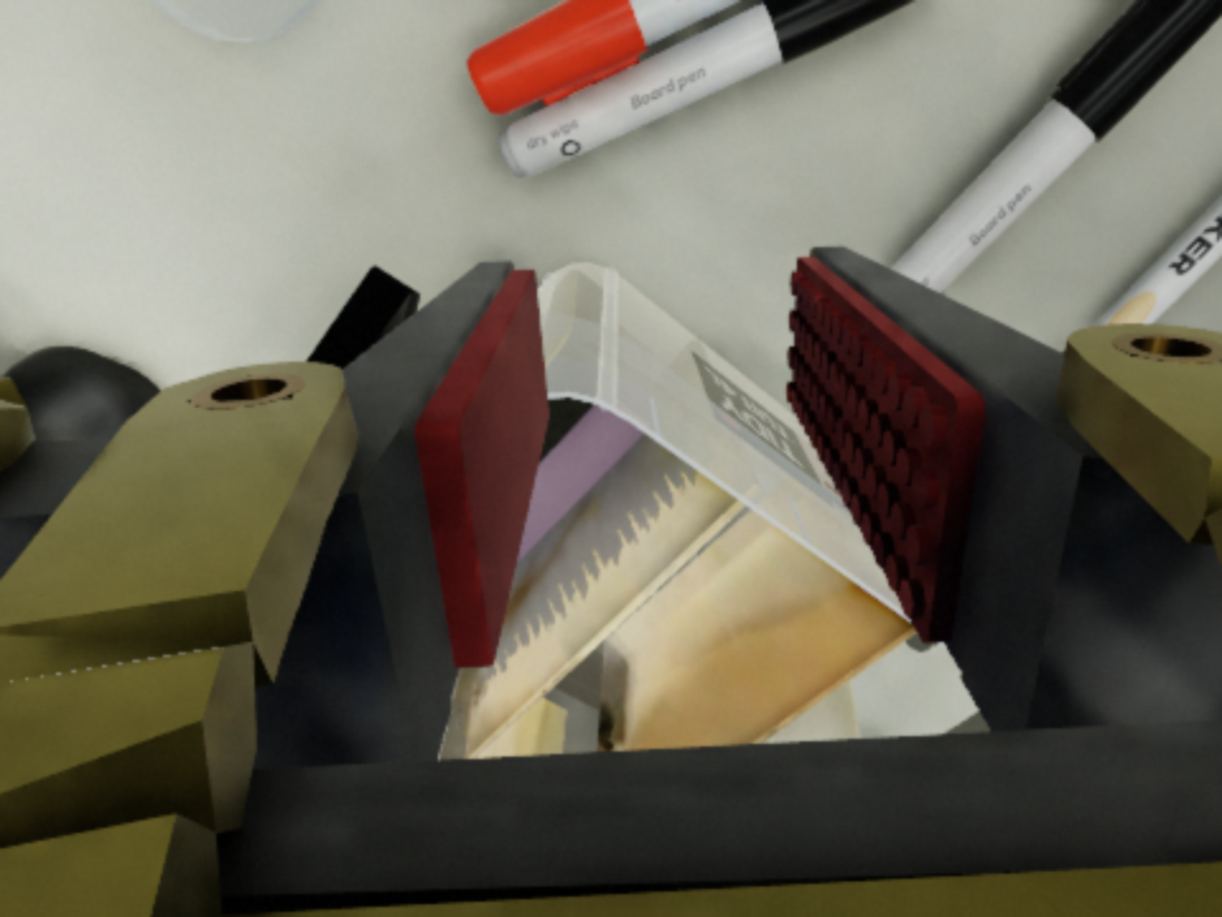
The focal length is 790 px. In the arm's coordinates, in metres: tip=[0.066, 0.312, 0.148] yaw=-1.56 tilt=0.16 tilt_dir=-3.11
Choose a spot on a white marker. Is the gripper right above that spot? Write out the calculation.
White marker: pixel (742, 52)
Where the gripper would land: (634, 123)
Offset right in the picture ~ 0.031 m
Offset up in the picture ~ 0.018 m
Picture right, in the arm's axes = (cos(yaw), sin(yaw)) = (cos(-1.56), sin(-1.56)) = (0.011, -1.000)
Picture up, in the arm's axes = (-sin(yaw), cos(yaw)) = (1.000, 0.011)
Move = offset right * picture right + offset up * picture up = 0.031 * (0.011, -1.000) + 0.018 * (1.000, 0.011) = (0.018, -0.031) m
New position = tip + move = (0.066, 0.312) + (0.018, -0.031) = (0.084, 0.281) m
Distance to move = sqrt(0.018**2 + (-0.031)**2) = 0.036 m
Lined up (within 0.02 m)? 0.036 >= 0.02, so no
